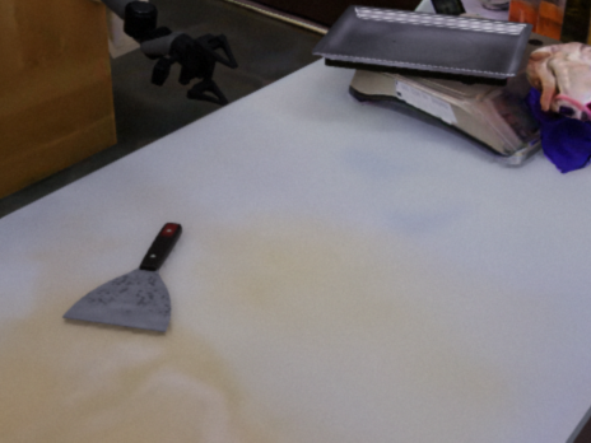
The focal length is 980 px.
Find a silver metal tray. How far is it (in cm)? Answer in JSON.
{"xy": [410, 37], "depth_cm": 173.5}
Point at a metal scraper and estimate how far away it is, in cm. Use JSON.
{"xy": [139, 288], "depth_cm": 119.8}
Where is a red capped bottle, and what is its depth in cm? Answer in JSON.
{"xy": [553, 14], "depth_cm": 194.6}
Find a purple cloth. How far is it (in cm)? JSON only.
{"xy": [572, 134], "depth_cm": 157.5}
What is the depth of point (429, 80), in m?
1.611
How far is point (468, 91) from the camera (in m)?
1.585
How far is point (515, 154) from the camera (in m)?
1.531
